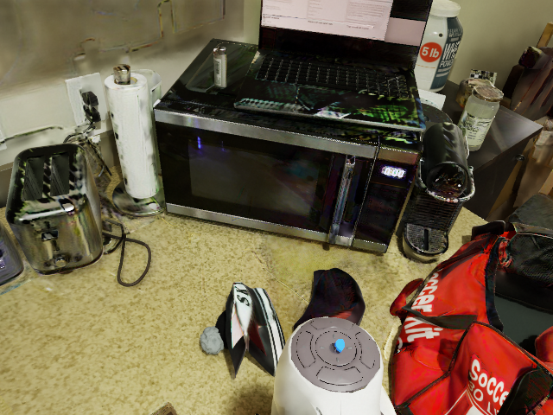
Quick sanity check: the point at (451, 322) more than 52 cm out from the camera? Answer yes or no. yes
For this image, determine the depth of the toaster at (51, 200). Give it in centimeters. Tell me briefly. The camera is 79.8 cm from the toaster at (51, 200).
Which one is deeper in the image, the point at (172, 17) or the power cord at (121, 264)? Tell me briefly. The farther one is the point at (172, 17).
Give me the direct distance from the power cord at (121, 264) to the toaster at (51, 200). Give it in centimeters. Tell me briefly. ~19.0 cm
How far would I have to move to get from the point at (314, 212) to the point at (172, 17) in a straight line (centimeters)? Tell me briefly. About 58.9 cm apart.
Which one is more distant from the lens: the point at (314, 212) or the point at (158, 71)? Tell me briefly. The point at (158, 71).
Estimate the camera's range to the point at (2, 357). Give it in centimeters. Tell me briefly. The depth is 74.2 cm.
